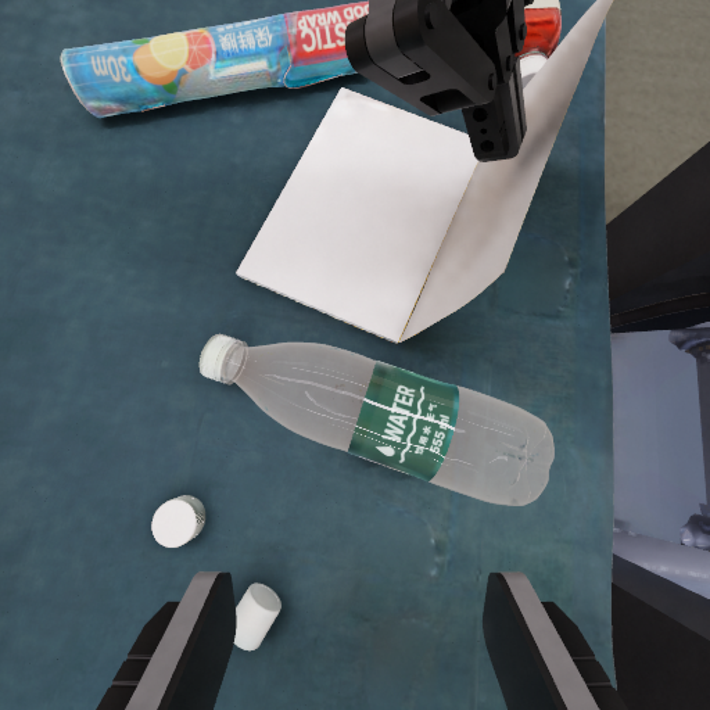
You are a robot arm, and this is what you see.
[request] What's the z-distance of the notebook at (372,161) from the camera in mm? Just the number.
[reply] 301
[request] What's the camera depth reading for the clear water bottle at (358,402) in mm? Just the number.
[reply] 200
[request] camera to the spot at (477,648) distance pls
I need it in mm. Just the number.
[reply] 227
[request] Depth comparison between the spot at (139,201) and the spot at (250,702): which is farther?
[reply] spot at (139,201)
